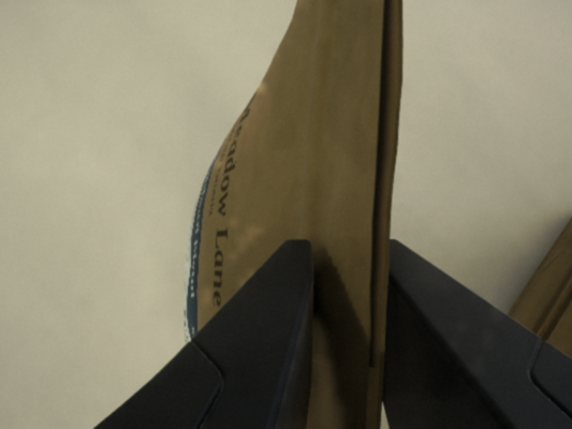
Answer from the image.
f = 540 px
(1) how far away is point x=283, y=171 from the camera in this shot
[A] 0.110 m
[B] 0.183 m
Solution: A
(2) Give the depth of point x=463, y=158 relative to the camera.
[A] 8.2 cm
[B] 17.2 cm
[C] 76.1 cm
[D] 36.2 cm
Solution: D
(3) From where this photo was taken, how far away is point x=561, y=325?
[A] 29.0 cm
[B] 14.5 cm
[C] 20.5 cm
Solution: A
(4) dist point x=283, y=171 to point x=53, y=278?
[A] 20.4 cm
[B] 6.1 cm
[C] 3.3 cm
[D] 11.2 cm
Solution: A
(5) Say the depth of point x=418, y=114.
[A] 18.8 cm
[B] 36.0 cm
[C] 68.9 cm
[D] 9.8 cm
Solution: B
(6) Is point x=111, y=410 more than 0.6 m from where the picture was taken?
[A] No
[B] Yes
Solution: A
